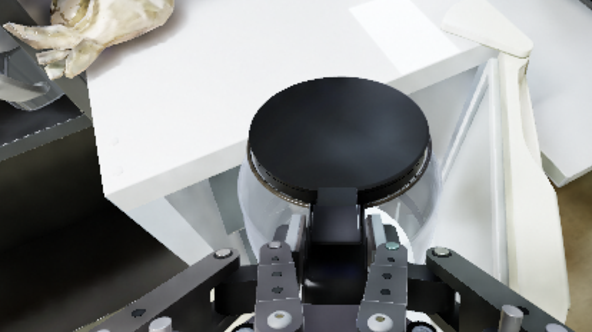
where's the crumpled bag at (x=82, y=6) from the tool tip, lateral vertical and depth
Roughly is fine. Spell it out.
Left: twenty-eight centimetres, up: fifteen centimetres, forward: twenty-five centimetres.
